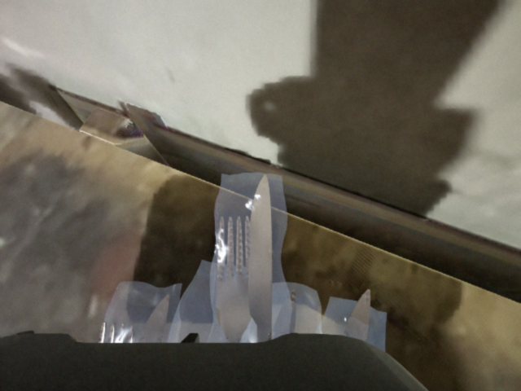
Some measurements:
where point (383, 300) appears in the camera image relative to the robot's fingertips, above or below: above
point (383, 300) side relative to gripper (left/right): right
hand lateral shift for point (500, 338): 14.6 centimeters to the right
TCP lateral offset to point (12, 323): 13.8 centimeters to the left
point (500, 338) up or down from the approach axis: down
